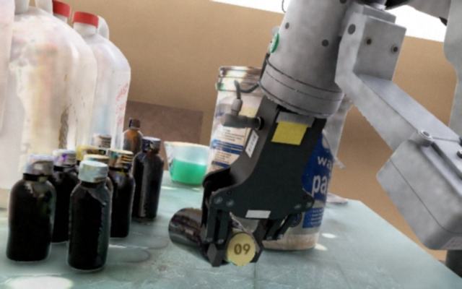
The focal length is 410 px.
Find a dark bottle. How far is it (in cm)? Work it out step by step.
Pixel: (93, 241)
Edges: (69, 224), (110, 227)
Size in the image = √((110 - 69)² + (227 - 224)²) = 41 px
Real size ≈ 3.9 cm
Distance from the camera = focal length × real size / size in the image = 410 × 3.9 / 41 = 39.0 cm
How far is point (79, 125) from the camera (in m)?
0.65
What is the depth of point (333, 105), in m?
0.27
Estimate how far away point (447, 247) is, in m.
0.16
